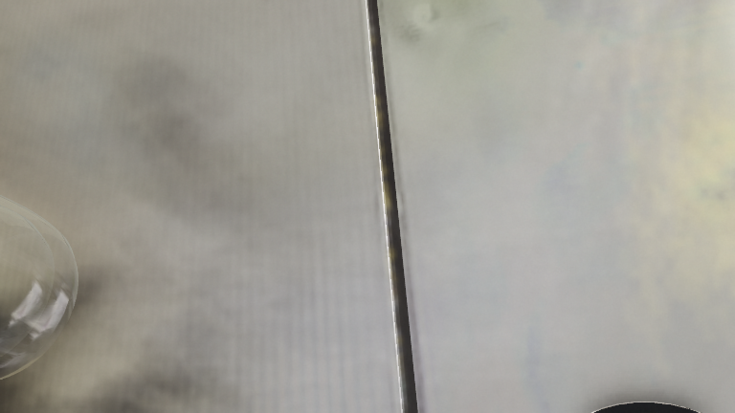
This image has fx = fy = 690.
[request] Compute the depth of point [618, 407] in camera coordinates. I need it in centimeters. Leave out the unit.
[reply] 17.1
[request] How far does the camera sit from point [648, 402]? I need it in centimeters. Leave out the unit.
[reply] 17.0
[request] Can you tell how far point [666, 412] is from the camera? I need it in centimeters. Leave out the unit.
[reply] 16.8
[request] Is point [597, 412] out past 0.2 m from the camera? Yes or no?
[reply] No
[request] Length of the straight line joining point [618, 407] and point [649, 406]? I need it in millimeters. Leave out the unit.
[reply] 7
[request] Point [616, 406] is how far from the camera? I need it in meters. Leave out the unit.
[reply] 0.171
